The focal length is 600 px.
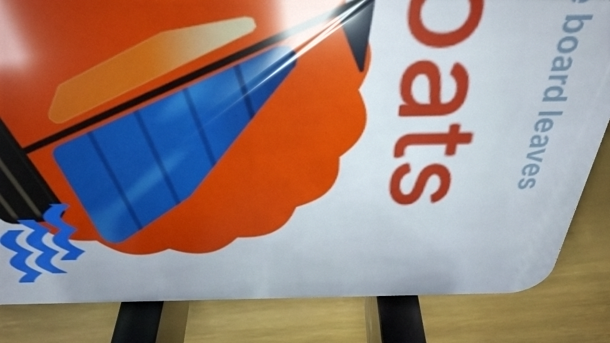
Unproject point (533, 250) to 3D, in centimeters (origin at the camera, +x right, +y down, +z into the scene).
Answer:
(3.7, 1.3, 9.7)

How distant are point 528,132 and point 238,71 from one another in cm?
4.0

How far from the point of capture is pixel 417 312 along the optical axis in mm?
102

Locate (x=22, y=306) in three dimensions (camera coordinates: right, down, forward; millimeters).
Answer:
(-61, 29, 130)

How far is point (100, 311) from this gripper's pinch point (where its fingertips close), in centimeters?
4.2

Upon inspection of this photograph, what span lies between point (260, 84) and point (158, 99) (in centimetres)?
1.3

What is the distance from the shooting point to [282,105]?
0.078 m

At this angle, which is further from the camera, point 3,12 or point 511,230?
point 511,230

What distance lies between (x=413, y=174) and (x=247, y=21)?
1.27 inches

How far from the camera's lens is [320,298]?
131mm

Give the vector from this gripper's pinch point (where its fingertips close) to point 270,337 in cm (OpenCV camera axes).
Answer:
(-0.2, 2.0, 1.7)

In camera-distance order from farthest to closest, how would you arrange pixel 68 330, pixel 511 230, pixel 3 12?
1. pixel 68 330
2. pixel 511 230
3. pixel 3 12

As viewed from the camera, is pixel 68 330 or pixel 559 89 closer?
pixel 559 89

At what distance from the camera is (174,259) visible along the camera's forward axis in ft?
0.316

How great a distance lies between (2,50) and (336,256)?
0.056 meters

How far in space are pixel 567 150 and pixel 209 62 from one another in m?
0.050

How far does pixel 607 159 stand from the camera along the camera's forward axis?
0.349 feet

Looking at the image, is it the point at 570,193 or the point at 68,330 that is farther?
the point at 68,330

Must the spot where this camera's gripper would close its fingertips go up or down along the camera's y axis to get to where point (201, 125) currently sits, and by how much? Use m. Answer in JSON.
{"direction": "up", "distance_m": 0.025}

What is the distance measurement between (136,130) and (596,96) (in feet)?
0.198

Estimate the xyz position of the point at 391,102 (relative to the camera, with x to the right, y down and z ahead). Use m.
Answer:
(0.011, -0.009, 0.078)

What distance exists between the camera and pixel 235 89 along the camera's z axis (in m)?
0.077

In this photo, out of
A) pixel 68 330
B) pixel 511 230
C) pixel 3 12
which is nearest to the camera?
pixel 3 12

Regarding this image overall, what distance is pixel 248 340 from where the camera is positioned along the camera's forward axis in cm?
14.1

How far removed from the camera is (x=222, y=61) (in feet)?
0.243

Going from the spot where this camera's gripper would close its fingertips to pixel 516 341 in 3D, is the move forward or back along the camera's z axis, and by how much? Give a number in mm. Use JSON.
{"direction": "forward", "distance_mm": 20}

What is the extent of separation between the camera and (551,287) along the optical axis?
0.130 meters
